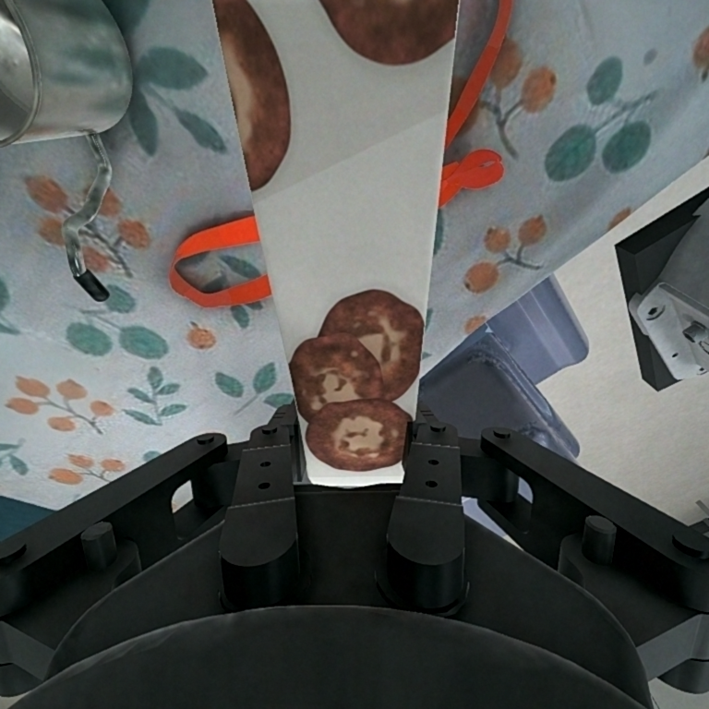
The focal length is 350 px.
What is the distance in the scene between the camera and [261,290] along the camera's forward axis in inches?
10.21

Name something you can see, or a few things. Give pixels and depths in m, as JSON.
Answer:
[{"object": "orange lanyard", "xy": [245, 227], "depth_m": 0.231}]

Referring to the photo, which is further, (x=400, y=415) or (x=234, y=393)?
(x=234, y=393)

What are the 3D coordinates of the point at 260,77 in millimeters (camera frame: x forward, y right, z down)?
(61, -16, -49)

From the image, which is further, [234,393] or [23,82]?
[234,393]

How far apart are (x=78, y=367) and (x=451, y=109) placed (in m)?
0.337

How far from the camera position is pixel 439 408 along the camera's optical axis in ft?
1.725

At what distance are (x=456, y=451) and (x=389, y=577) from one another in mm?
38

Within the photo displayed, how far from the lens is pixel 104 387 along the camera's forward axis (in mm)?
301

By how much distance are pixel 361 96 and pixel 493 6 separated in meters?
0.201

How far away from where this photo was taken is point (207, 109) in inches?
7.70

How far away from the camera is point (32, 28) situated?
0.375 ft

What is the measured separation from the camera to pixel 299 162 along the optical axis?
0.069 metres

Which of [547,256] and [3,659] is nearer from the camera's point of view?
[3,659]

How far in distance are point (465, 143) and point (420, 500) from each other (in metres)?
0.237

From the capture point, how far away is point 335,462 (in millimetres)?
133

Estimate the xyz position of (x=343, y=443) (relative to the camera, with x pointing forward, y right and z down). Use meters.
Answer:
(0.127, -0.004, 0.033)

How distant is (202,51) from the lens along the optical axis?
0.181 m
